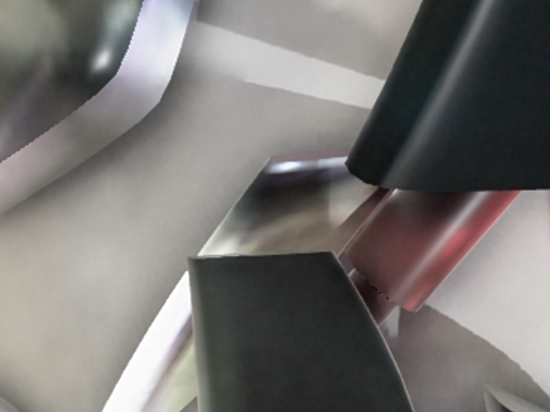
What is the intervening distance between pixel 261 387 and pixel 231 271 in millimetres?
14

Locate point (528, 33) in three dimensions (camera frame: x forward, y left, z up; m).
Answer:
(0.073, -0.025, 0.017)

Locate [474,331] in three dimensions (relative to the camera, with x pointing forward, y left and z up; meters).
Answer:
(0.106, -0.029, -0.018)

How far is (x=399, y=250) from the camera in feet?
0.32

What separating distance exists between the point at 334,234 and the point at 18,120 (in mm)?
44

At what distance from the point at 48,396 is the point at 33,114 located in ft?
0.15

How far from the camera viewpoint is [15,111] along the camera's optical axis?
0.11m

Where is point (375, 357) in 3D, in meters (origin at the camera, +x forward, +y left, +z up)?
(0.082, -0.011, -0.017)

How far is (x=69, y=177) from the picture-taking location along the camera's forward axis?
4.79 inches

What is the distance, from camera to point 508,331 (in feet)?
0.34

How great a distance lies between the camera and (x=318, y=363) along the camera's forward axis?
0.265 ft

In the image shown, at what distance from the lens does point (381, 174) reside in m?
0.08

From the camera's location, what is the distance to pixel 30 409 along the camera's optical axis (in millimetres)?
123

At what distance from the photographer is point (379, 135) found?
0.253ft

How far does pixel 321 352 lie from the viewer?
8.1 cm
